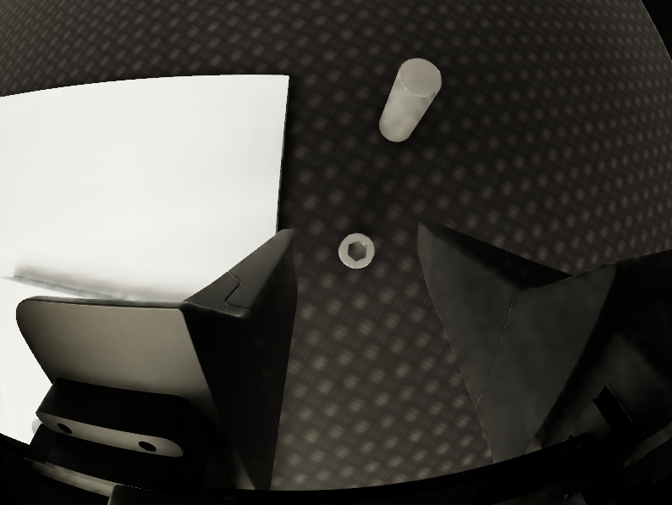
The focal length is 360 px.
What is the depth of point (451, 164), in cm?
16.5
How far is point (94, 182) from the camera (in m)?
0.157
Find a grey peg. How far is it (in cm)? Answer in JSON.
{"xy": [411, 104], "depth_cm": 12.5}
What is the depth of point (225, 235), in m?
0.153
